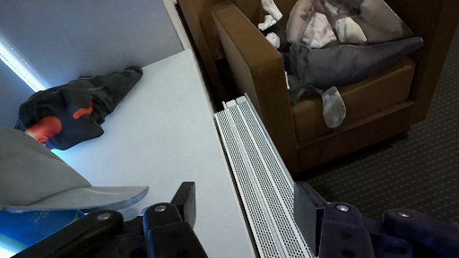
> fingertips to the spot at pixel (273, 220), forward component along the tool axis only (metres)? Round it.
0.34 m.
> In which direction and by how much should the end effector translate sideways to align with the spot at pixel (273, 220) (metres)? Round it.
Right 0.08 m.
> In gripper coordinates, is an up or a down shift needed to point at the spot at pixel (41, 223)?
Down.
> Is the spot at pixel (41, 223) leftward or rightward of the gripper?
Left.
